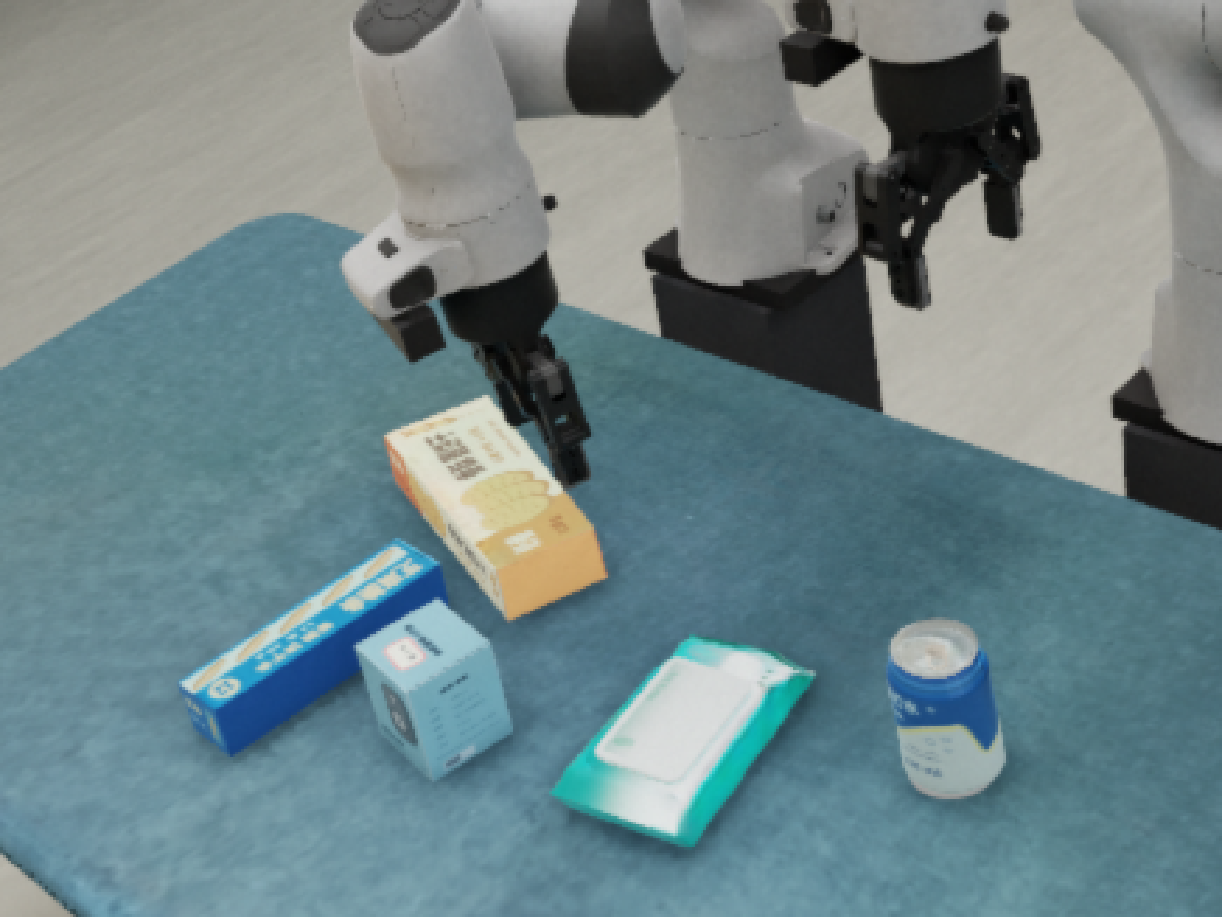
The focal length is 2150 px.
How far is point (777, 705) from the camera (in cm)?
146.4
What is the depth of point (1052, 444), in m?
2.90
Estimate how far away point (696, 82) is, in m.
1.84
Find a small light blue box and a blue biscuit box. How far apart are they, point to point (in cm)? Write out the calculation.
Small light blue box: pixel (421, 688), depth ~ 145.2 cm
Blue biscuit box: pixel (239, 699), depth ~ 154.0 cm
Gap in the image plane ~ 13.6 cm
Depth gap = 154.0 - 145.2 = 8.8 cm
Straight-line distance = sqrt(gap in the image plane**2 + depth gap**2) = sqrt(13.6**2 + 8.8**2) = 16.2 cm
